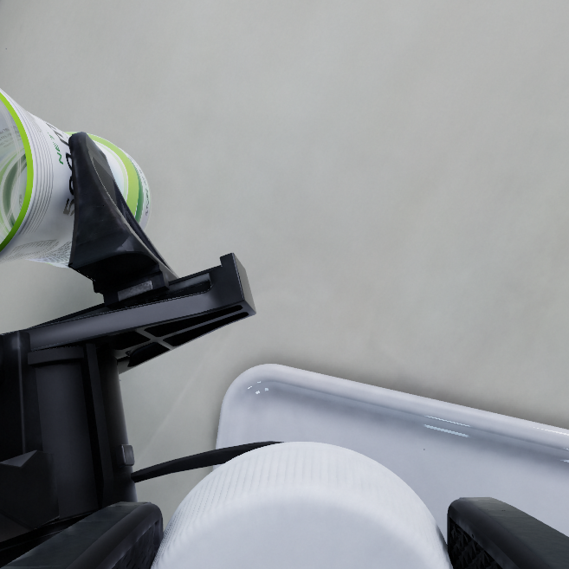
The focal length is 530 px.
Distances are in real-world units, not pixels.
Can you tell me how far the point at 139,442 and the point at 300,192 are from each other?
0.19m

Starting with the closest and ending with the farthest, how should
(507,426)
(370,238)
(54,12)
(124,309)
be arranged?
(124,309)
(507,426)
(370,238)
(54,12)

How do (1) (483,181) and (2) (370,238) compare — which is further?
(2) (370,238)

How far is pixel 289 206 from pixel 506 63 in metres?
0.14

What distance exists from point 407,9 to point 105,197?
195 millimetres

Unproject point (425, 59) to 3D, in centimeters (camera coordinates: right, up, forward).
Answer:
(7.6, 12.1, 27.4)

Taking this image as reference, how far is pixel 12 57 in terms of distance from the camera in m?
0.39

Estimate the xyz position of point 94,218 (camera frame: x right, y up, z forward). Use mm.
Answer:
(-68, 24, 191)

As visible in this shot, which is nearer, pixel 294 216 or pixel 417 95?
pixel 417 95

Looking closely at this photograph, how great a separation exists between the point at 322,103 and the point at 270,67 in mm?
41

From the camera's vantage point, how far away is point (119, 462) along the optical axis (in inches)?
7.12

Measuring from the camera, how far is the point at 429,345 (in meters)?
0.28

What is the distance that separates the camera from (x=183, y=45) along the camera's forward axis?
0.33 m

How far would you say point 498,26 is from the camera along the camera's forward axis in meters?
0.26

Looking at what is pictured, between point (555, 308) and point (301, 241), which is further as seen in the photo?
point (301, 241)

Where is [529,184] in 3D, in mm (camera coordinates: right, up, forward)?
(123, 50, 259)

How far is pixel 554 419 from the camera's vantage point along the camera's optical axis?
10.29 inches

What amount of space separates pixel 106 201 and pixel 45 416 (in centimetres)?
7.5

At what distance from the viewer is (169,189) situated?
13.32 inches

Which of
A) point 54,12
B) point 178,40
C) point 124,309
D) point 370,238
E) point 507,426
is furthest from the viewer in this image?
point 54,12

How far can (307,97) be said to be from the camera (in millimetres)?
300

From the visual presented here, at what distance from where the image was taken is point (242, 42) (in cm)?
31.4

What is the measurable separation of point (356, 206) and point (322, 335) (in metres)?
0.07
